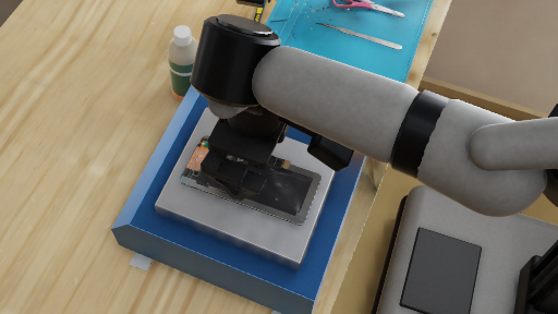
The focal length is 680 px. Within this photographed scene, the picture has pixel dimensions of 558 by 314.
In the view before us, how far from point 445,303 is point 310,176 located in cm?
78.2

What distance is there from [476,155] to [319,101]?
0.120 m

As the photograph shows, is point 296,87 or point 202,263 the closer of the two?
point 296,87

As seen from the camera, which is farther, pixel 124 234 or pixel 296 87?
pixel 124 234

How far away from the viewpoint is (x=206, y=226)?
0.788 m

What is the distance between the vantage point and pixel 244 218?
79.5 cm

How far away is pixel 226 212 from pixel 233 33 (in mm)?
322

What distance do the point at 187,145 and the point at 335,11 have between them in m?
0.421

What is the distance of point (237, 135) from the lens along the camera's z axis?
69.8cm

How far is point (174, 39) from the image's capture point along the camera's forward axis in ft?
3.041

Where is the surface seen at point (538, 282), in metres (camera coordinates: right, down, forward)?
(0.530, 0.257, 1.393)

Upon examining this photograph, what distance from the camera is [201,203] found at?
802 mm

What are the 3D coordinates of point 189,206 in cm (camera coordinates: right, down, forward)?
(-10.5, 5.8, 79.9)

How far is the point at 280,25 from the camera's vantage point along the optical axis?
1.109 m

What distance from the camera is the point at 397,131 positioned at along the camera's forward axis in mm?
486

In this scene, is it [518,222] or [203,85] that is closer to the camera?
[203,85]

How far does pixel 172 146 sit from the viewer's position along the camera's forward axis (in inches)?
34.21
